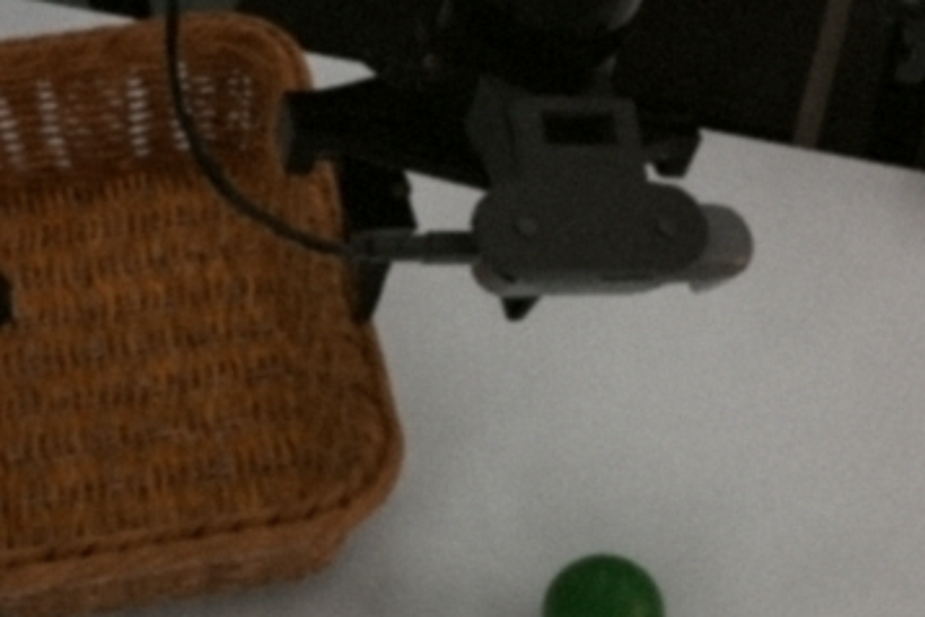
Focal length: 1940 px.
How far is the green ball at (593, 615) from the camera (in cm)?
69.4
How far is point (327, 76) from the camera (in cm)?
91.7
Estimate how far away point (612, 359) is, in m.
0.81
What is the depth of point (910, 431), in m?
0.78
